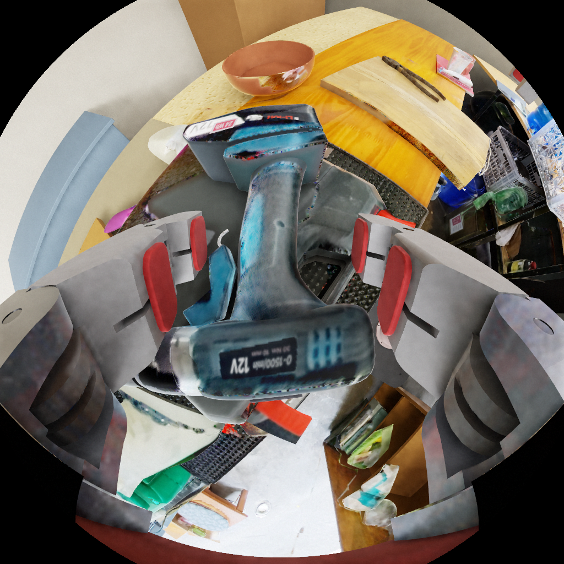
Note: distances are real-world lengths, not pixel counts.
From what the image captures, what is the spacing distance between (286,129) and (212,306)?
13.3 cm

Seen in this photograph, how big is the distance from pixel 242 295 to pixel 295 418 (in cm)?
11.4

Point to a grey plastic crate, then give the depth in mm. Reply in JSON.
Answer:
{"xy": [493, 187], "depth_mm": 645}

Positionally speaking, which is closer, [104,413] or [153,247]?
[104,413]

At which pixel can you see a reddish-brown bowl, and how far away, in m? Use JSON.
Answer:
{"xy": [273, 77], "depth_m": 0.257}

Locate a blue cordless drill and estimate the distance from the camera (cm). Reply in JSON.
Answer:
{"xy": [208, 357], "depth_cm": 11.4}

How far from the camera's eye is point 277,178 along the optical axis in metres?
0.141

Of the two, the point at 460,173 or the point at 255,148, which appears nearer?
the point at 255,148

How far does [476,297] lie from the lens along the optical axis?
0.120ft

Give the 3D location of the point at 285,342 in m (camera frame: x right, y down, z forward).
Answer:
(0.002, 0.032, 0.113)

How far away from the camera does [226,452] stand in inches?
10.86

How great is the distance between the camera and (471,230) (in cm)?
92.8

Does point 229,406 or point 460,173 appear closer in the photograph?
point 229,406

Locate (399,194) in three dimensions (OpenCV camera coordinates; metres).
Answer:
(0.183, -0.136, 0.287)

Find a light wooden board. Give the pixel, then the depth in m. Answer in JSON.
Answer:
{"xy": [364, 90], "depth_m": 0.292}

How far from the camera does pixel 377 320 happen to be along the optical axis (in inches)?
38.61

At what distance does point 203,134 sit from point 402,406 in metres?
1.257

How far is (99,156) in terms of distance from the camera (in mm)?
558

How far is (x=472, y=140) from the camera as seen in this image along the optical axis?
0.884ft

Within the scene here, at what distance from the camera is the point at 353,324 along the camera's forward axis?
0.381 feet

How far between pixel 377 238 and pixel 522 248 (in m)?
1.205
